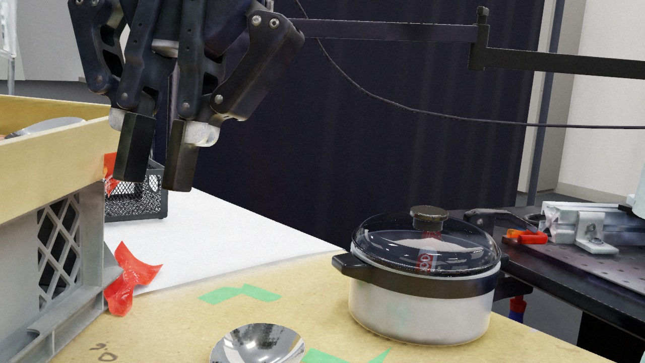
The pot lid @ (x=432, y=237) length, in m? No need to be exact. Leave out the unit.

0.12

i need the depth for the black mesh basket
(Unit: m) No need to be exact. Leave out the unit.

0.78

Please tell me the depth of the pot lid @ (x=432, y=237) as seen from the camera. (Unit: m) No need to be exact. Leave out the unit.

0.52

